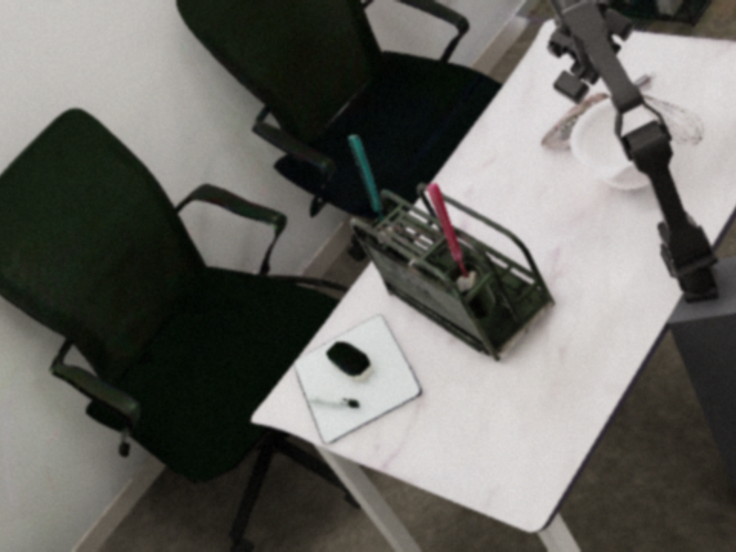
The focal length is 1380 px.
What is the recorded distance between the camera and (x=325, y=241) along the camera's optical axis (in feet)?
13.558

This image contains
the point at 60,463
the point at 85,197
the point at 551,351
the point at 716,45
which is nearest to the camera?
the point at 551,351

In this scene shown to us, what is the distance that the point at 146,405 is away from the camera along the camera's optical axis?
11.244 ft

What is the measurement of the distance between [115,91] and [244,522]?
1.134 metres

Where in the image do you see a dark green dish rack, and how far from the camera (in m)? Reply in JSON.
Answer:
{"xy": [511, 310], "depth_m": 2.696}

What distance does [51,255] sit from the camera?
10.821 ft

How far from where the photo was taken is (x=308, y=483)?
3.656 m

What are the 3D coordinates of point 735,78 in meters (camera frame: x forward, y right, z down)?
(2.966, 0.793, -0.425)

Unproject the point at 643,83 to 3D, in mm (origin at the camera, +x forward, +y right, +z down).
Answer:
(3045, 609, -426)

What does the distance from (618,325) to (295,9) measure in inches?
55.68

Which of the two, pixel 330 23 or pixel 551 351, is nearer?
pixel 551 351

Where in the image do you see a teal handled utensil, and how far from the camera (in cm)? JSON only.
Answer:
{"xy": [359, 158], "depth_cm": 278.3}

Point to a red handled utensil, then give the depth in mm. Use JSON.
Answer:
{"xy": [446, 224], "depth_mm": 2602}

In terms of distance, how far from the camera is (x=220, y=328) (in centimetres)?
349.7

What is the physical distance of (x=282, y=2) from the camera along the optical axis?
360.1cm

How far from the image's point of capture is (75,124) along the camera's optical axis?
3.321 metres

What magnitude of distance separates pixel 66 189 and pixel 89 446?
76.2cm

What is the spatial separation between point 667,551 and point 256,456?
3.952 ft

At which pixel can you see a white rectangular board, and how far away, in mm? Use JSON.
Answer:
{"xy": [318, 370], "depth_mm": 2899}

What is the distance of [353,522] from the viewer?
3.516m

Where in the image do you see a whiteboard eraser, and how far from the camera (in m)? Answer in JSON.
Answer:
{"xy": [362, 368], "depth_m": 2.813}

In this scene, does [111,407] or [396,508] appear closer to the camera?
[111,407]
